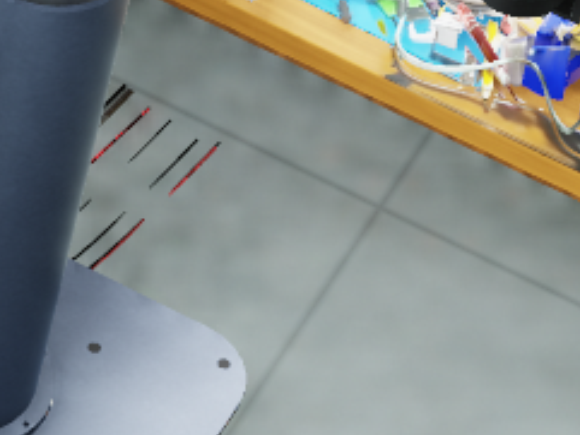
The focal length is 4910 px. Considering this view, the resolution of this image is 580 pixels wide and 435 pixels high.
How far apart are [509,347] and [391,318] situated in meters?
0.126

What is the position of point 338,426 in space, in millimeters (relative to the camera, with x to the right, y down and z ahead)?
(49, 211, 4952)

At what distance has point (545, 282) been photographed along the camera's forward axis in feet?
16.868

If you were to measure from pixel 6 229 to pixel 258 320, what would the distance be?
77.9 centimetres

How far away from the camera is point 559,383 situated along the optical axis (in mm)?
5050

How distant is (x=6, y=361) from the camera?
174.38 inches

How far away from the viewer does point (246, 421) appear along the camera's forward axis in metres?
4.933

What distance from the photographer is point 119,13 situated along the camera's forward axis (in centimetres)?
414.0

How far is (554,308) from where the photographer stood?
511.9 centimetres

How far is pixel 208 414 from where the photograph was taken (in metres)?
4.582

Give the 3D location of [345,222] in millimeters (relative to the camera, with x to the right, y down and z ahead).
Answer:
(58, 5, 5143)

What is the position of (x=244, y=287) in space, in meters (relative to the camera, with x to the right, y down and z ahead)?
(-0.047, 0.072, 5.054)

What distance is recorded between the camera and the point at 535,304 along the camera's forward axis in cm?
511.8

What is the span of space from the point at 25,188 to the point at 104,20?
0.663 feet

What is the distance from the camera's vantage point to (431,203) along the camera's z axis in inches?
204.18
